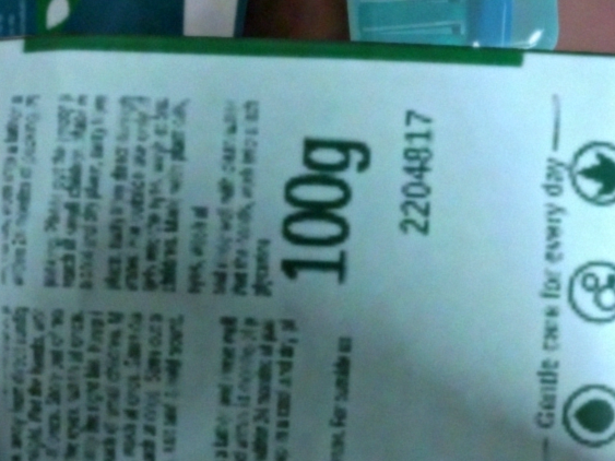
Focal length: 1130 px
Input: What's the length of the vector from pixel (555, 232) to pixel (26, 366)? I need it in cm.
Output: Approximately 4.0cm.
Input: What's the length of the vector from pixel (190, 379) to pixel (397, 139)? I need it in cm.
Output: Approximately 2.3cm.
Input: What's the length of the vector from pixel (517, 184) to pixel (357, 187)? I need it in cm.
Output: Approximately 1.2cm.
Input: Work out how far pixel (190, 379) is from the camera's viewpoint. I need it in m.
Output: It's about 0.083m away.
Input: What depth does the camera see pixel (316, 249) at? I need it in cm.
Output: Looks like 8.3cm.
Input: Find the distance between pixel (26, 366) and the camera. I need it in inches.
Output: The depth is 3.3in.
